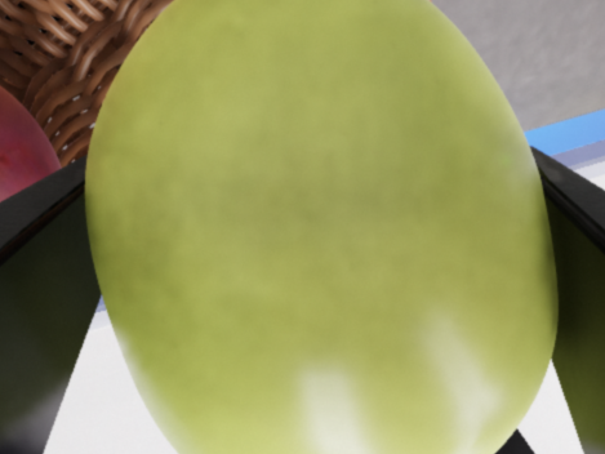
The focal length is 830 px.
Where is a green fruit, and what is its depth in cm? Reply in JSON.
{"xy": [284, 142], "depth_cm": 8.9}
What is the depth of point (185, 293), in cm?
8.9
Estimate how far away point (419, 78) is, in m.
0.099
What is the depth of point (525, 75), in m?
0.335
